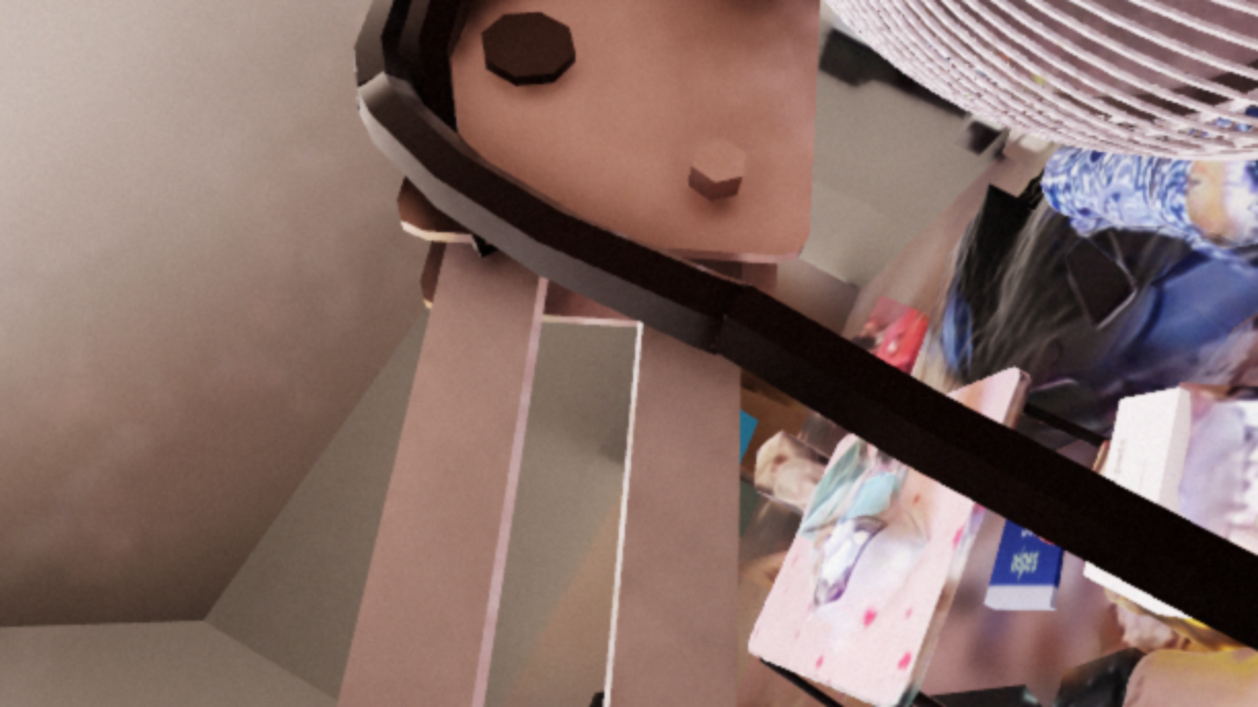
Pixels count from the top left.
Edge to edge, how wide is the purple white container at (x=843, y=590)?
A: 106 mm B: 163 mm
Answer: B
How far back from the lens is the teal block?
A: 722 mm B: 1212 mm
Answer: B
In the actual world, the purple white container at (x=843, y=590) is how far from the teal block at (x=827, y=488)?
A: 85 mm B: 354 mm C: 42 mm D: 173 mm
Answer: B
